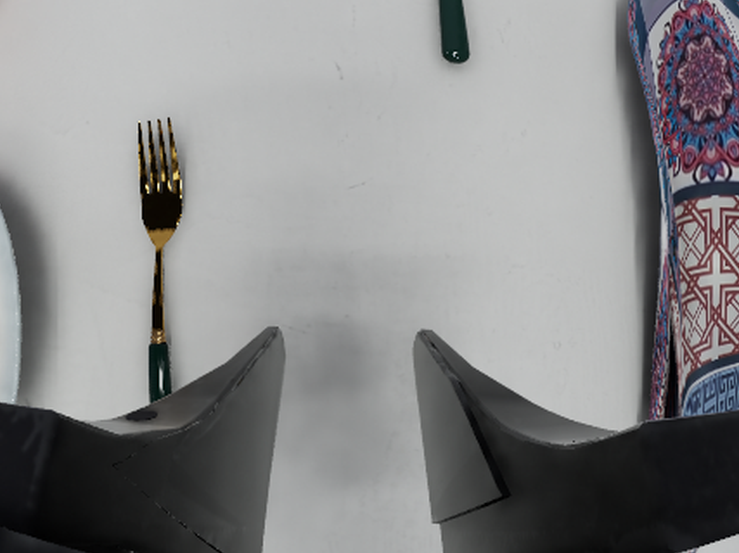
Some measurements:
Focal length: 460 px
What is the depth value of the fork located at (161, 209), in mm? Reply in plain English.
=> The fork located at (161, 209) lies at roughly 222 millimetres from the camera.
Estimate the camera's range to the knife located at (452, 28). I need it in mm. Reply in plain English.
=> Along the camera's viewing axis, the knife located at (452, 28) is 233 millimetres out.
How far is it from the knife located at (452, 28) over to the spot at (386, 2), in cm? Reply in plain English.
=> The actual distance between the knife located at (452, 28) and the spot at (386, 2) is close to 4.5 centimetres.
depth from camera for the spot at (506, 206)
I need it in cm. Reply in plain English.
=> In camera coordinates, the spot at (506, 206) has a depth of 23.3 centimetres.
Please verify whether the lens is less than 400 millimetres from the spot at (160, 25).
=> yes
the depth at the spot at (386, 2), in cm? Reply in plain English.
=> The estimated depth of the spot at (386, 2) from the camera is 24.4 centimetres.
